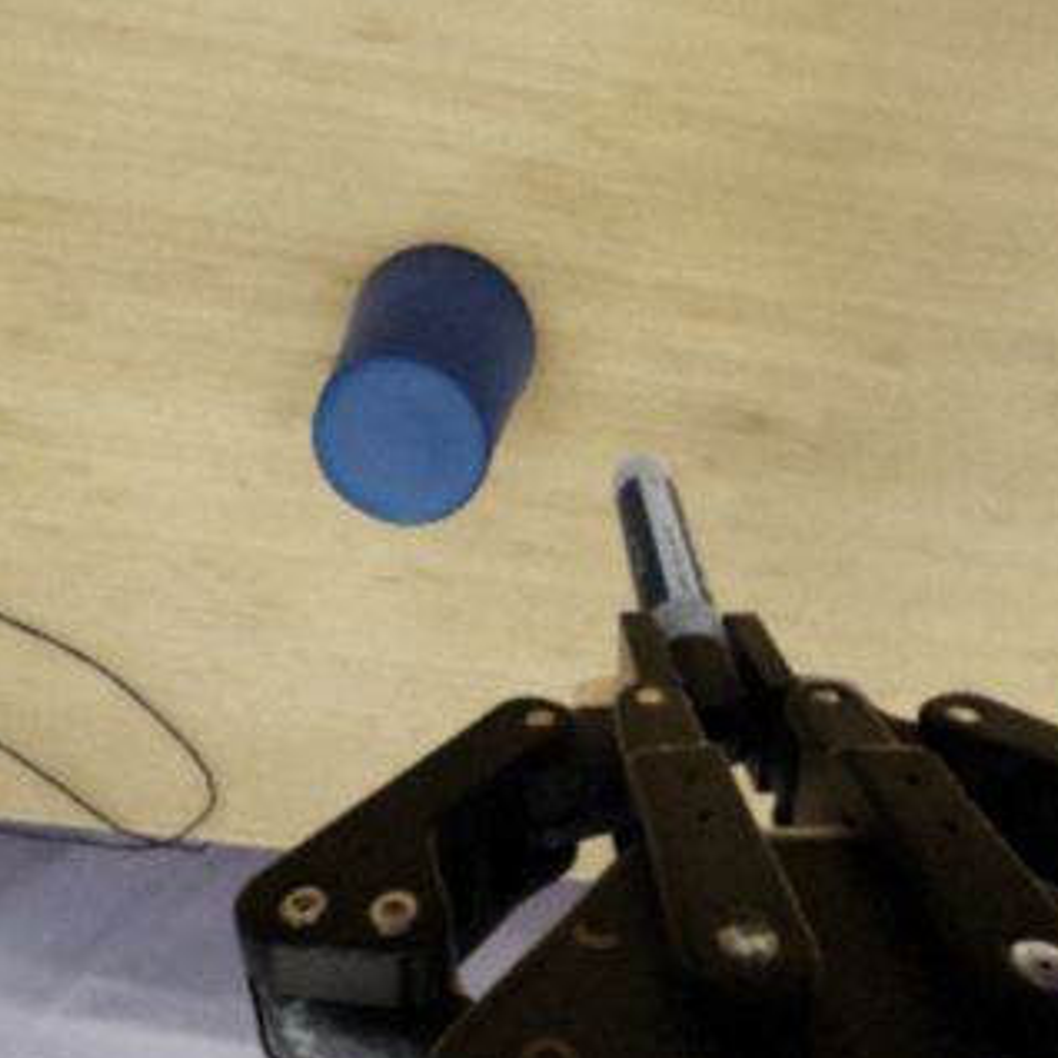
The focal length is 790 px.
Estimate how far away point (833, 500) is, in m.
0.40
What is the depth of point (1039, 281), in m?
0.34
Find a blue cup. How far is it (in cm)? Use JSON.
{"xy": [430, 390], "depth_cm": 25.2}
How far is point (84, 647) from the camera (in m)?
0.47
